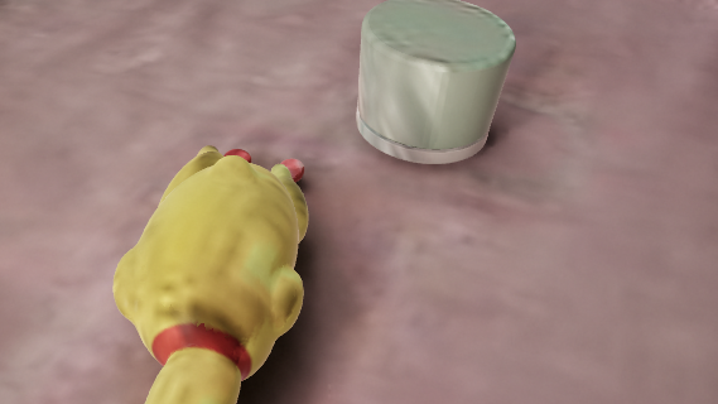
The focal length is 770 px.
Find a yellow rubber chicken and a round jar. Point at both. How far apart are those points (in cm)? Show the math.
Yellow rubber chicken: pixel (218, 313), depth ≈ 17.7 cm
Round jar: pixel (457, 53), depth ≈ 25.5 cm
Offset across the image ≈ 10.4 cm
Depth offset = 25.5 - 17.7 = 7.8 cm
Total distance = √(offset across the image² + depth offset²) = √(10.4² + 7.8²) = 13.0 cm
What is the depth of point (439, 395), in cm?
20.1
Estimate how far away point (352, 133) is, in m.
0.291
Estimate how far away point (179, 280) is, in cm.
18.0
